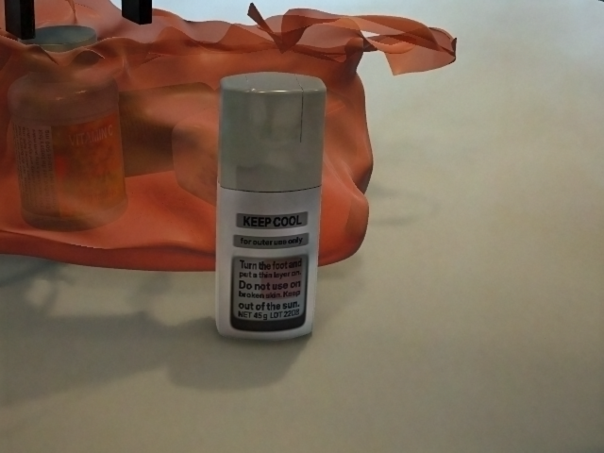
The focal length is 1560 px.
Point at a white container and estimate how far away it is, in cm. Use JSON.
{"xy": [247, 289], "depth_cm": 69.8}
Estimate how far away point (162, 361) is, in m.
0.687
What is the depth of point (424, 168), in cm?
92.9
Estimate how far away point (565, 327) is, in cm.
73.7
